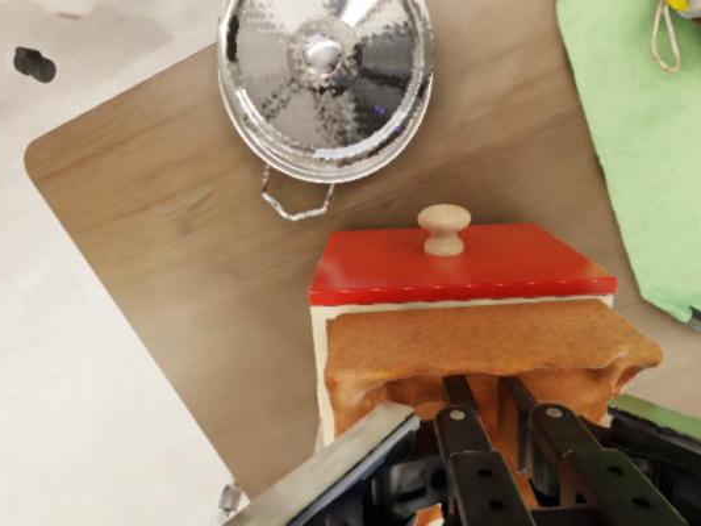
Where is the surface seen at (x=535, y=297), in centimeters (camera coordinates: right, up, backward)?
(6.9, -1.3, -15.9)

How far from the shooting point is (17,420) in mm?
1222

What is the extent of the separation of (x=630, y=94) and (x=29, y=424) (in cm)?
153.2

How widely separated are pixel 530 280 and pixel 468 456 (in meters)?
0.09

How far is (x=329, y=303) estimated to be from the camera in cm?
16.3

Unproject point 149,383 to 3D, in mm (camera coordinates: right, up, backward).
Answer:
(-528, -316, -1156)

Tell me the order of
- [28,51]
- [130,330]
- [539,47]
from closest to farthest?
[539,47], [28,51], [130,330]

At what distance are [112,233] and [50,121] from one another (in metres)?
0.90

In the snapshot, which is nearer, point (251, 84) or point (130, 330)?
point (251, 84)

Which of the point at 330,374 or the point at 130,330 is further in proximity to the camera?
the point at 130,330

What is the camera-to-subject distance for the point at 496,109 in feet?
0.75

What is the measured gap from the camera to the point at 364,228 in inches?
9.97

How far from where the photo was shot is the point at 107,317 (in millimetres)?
1101

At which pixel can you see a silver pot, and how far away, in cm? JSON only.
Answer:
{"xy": [346, 172], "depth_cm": 21.7}

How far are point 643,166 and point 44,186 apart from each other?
1.112ft

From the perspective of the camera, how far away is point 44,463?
4.155ft

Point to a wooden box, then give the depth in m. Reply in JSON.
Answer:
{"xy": [345, 270], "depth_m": 0.182}

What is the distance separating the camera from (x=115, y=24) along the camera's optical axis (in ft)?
2.90

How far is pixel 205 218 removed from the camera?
25.7 cm
